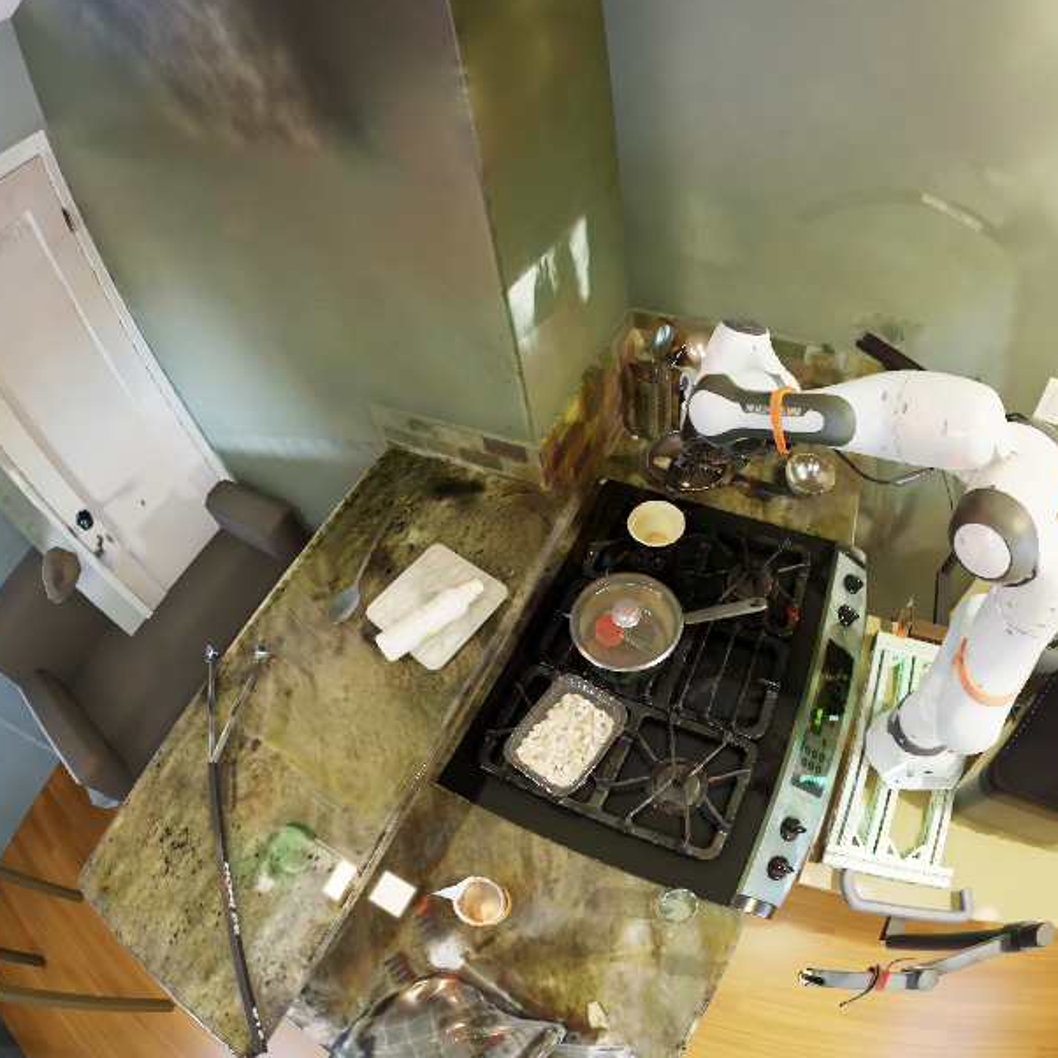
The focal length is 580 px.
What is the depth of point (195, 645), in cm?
173.0
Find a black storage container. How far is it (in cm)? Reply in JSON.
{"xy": [1057, 758], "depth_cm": 61.6}
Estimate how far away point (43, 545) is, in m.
1.40
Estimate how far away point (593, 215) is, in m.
1.06
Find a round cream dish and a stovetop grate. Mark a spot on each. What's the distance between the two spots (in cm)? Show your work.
Round cream dish: pixel (652, 521), depth ≈ 118.6 cm
Stovetop grate: pixel (691, 607), depth ≈ 108.7 cm
Gap in the image plane ≈ 17.4 cm
Depth gap = 118.6 - 108.7 = 9.9 cm
Straight-line distance = sqrt(gap in the image plane^2 + depth gap^2) = sqrt(17.4^2 + 9.9^2) = 20.0 cm
